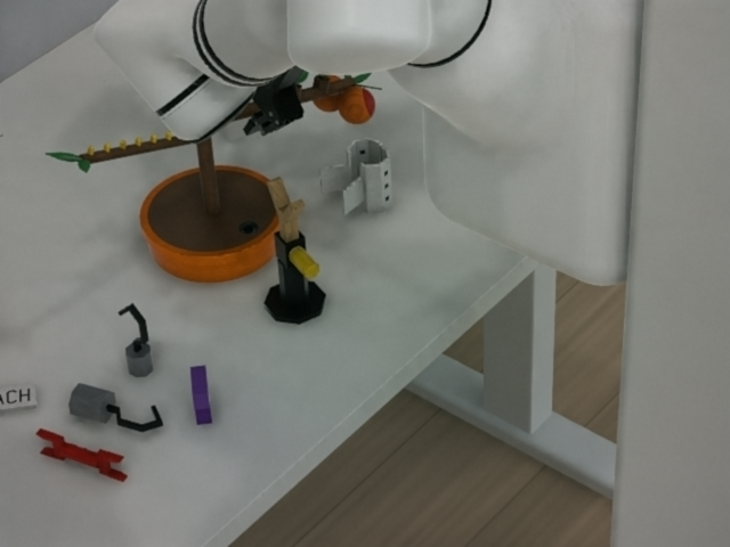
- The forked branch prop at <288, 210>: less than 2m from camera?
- Yes.
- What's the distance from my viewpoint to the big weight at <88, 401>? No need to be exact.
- 1.6m.
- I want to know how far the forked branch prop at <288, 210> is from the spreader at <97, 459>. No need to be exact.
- 0.3m.
